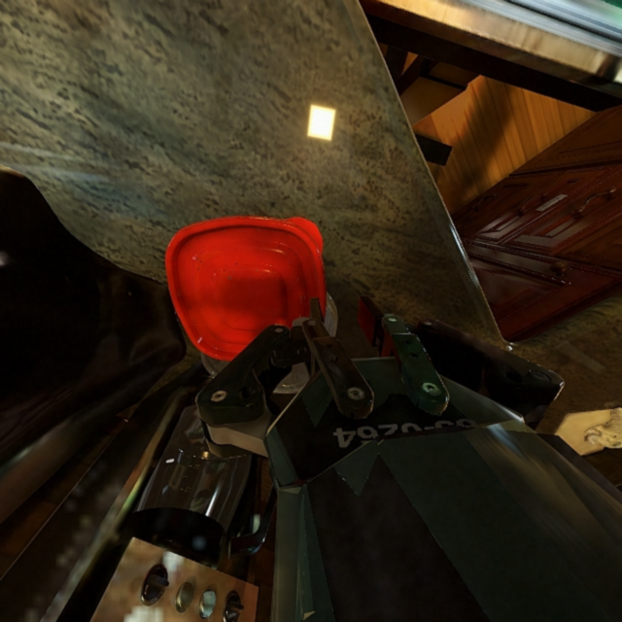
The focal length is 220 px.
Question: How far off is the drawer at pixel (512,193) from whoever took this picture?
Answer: 34.0 in

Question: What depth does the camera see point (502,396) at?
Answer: 3.3 in

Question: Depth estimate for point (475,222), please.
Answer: 34.2 in

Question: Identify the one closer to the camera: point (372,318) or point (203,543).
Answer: point (372,318)

